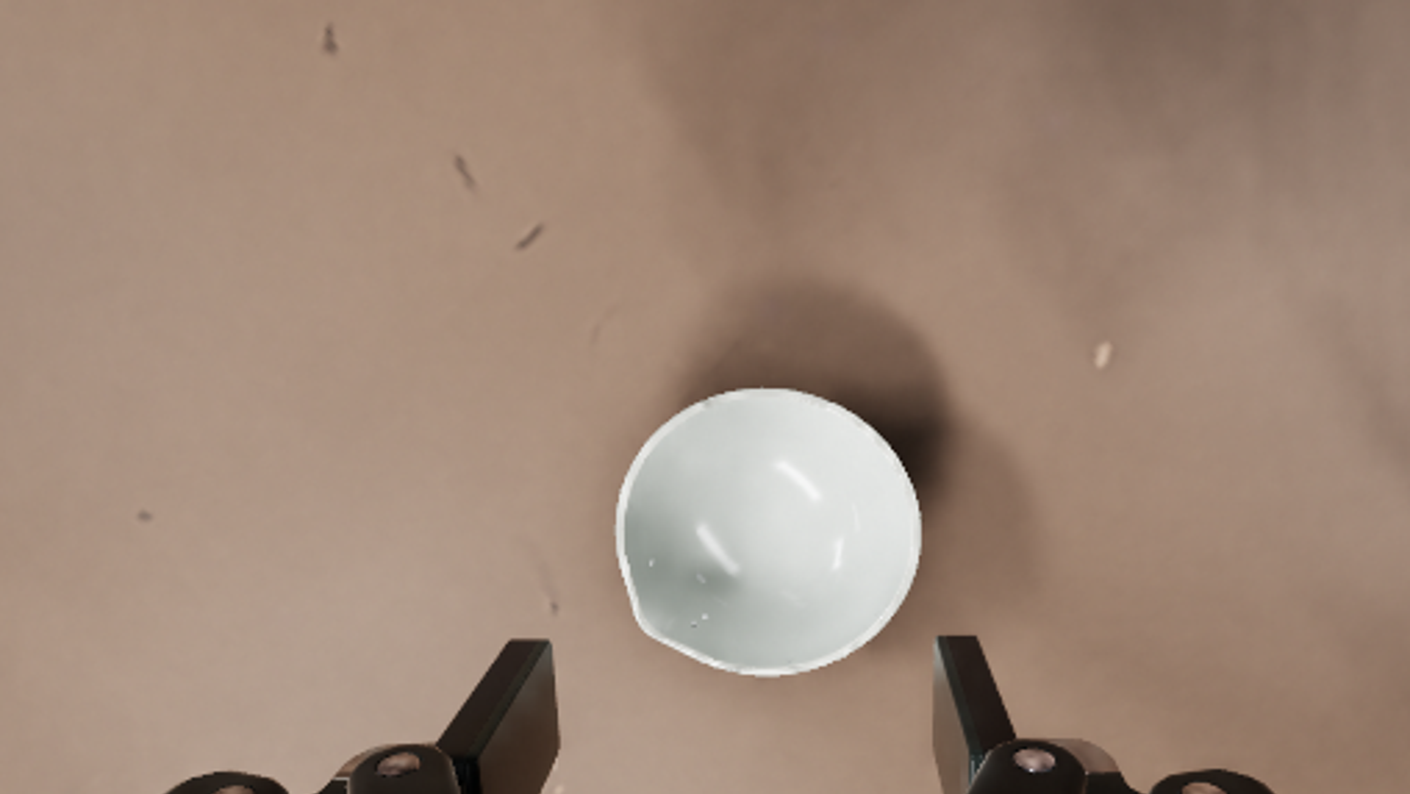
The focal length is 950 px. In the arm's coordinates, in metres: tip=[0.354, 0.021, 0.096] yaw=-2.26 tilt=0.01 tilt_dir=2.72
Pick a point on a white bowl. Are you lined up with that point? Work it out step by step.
White bowl: at (759, 556)
Where the gripper would land: (765, 543)
Gap right in the image ≈ -0.002 m
Gap up in the image ≈ -0.003 m
Image right, in the arm's axes = (cos(yaw), sin(yaw)) = (cos(-2.26), sin(-2.26)) = (-0.636, -0.772)
Image up, in the arm's axes = (-sin(yaw), cos(yaw)) = (0.772, -0.636)
Move = gap right * image right + gap up * image up = -0.002 * (-0.636, -0.772) + (-0.003) * (0.772, -0.636) = (-0.001, 0.003) m
New position = tip + move = (0.354, 0.021) + (-0.001, 0.003) = (0.353, 0.024) m
Length of the move = sqrt((-0.001)^2 + 0.003^2) = 0.003 m
Lined up (within 0.02 m)? 0.003 < 0.02, so yes
